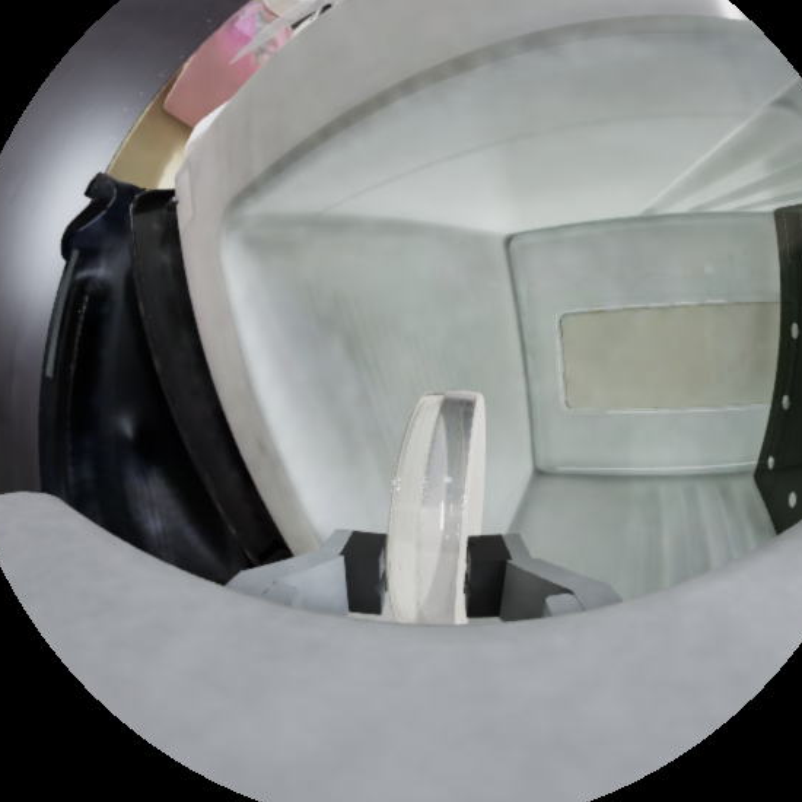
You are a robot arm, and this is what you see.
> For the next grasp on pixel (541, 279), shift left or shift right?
right
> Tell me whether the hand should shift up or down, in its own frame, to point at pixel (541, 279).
up
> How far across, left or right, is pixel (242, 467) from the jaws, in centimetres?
left 8.1 centimetres
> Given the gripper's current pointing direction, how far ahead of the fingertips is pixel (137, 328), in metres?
roughly 0.014 metres
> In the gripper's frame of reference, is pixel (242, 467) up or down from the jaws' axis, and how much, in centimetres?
up 1.1 centimetres
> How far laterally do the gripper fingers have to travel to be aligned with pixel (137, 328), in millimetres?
left 130 millimetres
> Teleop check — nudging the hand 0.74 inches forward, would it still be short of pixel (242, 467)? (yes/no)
yes
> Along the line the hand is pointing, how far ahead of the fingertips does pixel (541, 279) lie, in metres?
roughly 0.199 metres
